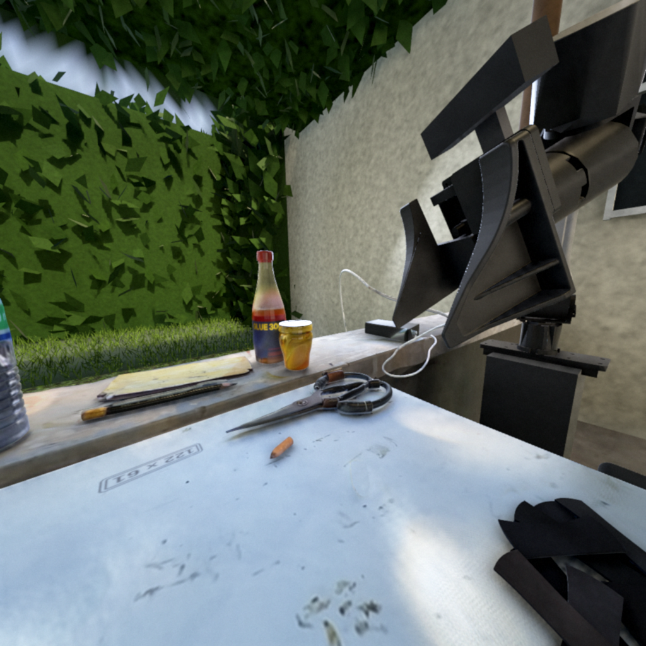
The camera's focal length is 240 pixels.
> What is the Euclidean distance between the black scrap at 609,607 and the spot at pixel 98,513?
That's roughly 31 cm.
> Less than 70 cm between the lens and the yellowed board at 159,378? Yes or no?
yes
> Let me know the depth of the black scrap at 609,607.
About 12 cm.
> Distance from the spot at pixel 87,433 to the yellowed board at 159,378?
About 13 cm, straight-line.
